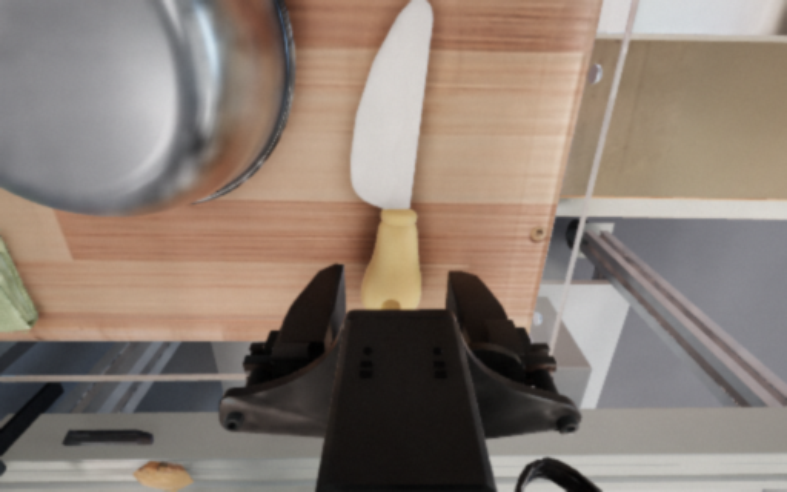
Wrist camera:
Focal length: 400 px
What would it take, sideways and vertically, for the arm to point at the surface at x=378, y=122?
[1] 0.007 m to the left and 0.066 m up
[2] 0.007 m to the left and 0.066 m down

1

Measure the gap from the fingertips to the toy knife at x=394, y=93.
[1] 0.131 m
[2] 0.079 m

2

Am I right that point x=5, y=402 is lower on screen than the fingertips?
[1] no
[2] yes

2

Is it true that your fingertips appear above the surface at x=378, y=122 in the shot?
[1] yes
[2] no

2

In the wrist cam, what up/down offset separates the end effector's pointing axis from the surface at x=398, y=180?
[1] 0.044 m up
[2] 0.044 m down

1

